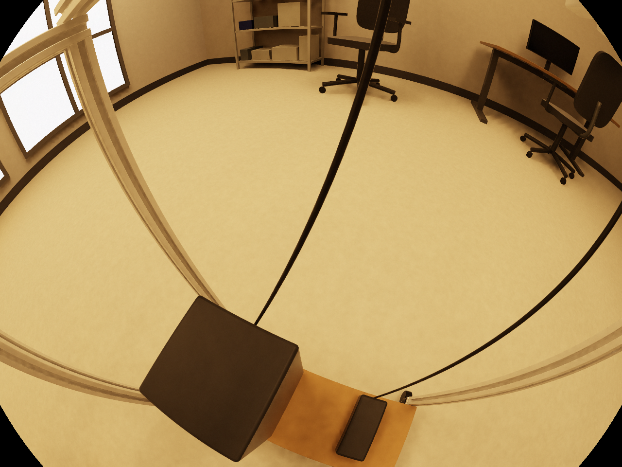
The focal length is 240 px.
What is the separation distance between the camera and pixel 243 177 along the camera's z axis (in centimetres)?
103.6

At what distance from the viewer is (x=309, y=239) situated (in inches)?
32.25

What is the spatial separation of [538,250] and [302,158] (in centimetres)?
122.0

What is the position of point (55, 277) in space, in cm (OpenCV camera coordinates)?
(-116.9, 19.9, 66.7)

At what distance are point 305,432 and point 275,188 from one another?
2.793 ft

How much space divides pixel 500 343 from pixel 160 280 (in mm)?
1131

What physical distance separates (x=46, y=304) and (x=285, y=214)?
1162mm

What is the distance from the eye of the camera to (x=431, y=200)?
3.128ft

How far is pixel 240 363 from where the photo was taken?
25.6 centimetres

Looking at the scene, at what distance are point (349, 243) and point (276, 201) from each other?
0.332m

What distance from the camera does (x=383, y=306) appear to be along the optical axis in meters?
0.665

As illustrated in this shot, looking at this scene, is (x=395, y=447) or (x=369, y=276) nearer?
(x=395, y=447)

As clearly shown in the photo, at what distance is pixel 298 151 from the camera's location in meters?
1.172

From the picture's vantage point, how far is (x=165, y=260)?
0.754 meters

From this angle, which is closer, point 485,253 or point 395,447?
point 395,447

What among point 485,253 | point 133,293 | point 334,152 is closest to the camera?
point 133,293

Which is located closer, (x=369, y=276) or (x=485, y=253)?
(x=369, y=276)

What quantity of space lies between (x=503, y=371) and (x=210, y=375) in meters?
0.790

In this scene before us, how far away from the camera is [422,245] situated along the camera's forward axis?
2.631 ft

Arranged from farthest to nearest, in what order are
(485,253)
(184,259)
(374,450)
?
(485,253) → (374,450) → (184,259)

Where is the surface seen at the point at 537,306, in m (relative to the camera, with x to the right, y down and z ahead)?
(0.154, 0.050, 0.110)

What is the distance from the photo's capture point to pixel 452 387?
0.495 m

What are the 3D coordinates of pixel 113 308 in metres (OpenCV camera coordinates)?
(-0.680, 0.257, 0.622)
